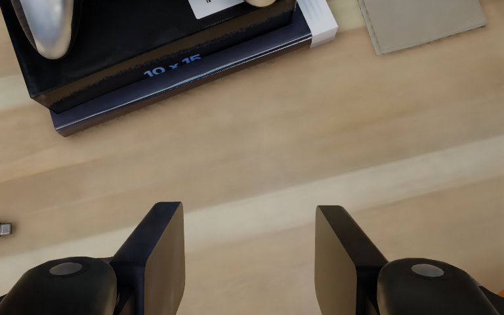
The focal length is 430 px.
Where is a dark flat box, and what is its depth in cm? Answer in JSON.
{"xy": [261, 50], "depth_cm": 30.1}
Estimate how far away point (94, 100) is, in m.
0.296
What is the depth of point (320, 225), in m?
0.093
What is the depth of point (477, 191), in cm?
29.1
